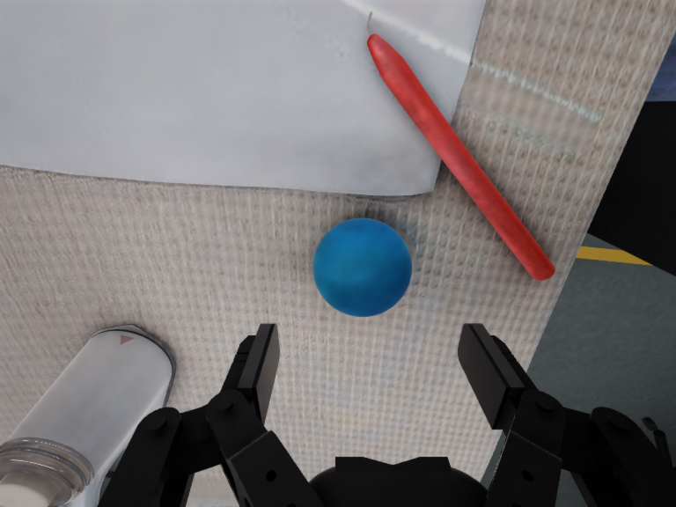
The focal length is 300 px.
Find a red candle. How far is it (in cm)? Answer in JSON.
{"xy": [499, 209], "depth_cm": 19.4}
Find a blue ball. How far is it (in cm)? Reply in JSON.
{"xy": [356, 258], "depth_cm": 16.6}
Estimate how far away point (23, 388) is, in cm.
28.5
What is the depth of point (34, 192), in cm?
20.4
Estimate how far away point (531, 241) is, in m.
0.205
